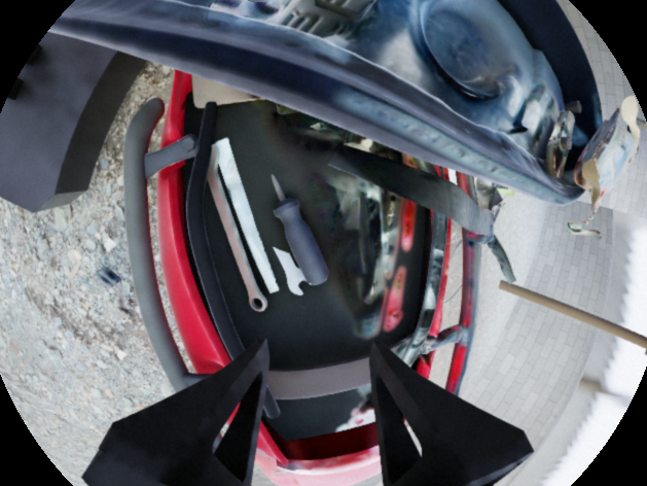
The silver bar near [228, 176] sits 17.5 centimeters from the camera.
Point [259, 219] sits 18.5 centimeters from the camera.
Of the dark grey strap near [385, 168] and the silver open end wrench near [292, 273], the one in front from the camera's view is the dark grey strap.
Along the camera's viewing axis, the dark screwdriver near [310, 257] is 18.1 centimeters out.
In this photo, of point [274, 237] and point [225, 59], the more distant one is point [274, 237].
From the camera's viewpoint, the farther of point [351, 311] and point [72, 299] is point [72, 299].
